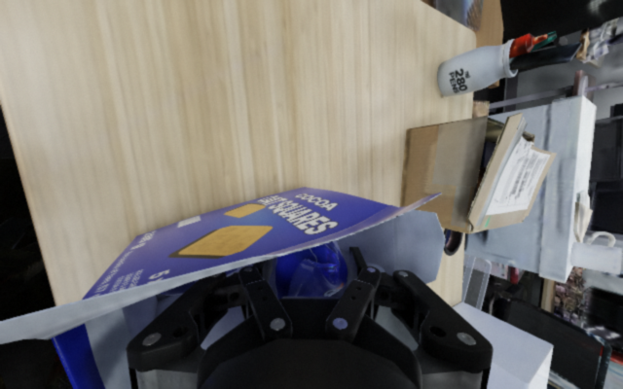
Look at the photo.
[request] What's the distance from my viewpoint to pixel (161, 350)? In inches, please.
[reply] 3 inches
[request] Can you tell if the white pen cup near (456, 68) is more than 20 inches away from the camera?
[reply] no
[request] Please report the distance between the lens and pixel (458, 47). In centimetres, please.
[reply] 42 centimetres
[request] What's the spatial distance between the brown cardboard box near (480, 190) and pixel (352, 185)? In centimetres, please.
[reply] 16 centimetres
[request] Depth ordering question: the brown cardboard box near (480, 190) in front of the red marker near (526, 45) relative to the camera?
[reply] yes
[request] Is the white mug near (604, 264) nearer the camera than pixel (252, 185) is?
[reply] no
